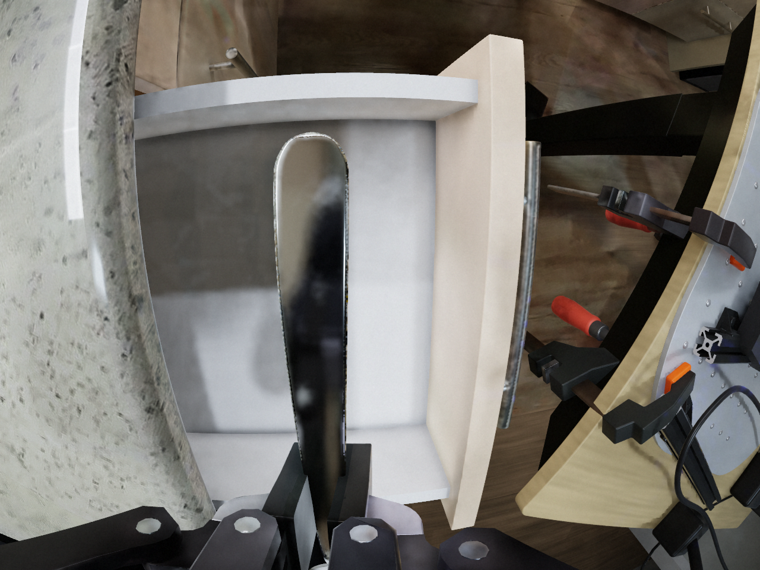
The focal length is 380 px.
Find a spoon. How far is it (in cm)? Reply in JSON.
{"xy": [314, 246], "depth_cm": 6.7}
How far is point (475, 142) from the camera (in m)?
0.17
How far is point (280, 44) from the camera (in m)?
0.81
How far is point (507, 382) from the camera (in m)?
0.25
